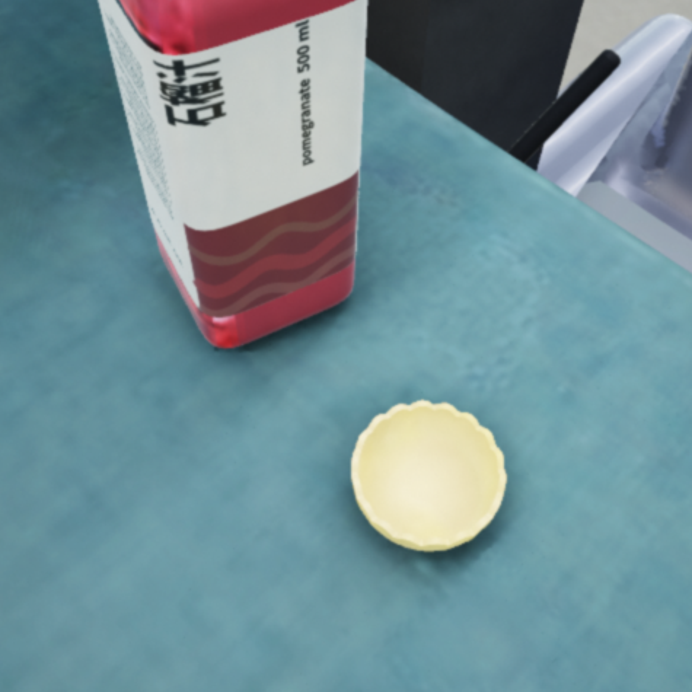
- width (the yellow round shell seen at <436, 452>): 47 millimetres
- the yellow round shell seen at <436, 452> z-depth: 297 millimetres
